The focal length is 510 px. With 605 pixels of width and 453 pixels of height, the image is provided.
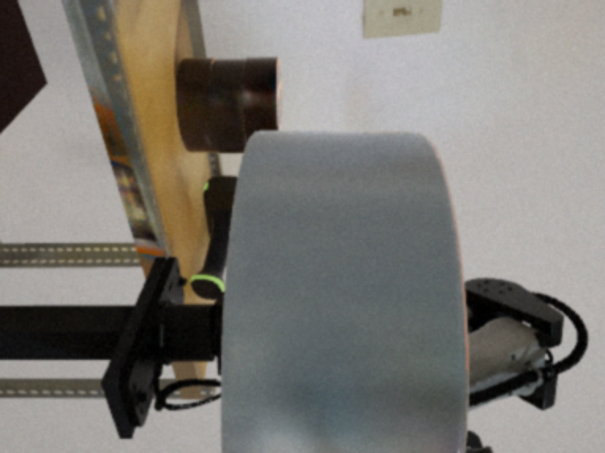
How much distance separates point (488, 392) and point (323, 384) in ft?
1.19

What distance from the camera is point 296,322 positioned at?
0.352 ft

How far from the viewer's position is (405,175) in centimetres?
12.5

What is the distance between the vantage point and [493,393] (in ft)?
1.38

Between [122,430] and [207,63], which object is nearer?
[122,430]

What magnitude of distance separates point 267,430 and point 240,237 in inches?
1.64

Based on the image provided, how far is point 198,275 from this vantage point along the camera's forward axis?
2.404 ft

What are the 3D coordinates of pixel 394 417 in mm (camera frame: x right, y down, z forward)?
(19, 40, 106)

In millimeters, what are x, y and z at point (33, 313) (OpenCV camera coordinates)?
(-298, 96, 558)

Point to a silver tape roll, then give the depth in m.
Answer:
[340, 341], 0.106 m

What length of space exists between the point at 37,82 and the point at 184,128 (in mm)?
285

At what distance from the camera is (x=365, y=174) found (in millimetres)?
125

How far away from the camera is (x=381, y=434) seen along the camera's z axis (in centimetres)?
10.6

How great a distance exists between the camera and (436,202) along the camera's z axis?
0.389 ft

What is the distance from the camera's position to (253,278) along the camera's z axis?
11.0 centimetres

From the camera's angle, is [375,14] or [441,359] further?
[375,14]

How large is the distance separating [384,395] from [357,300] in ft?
0.07

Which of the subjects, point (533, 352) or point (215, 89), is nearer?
point (533, 352)
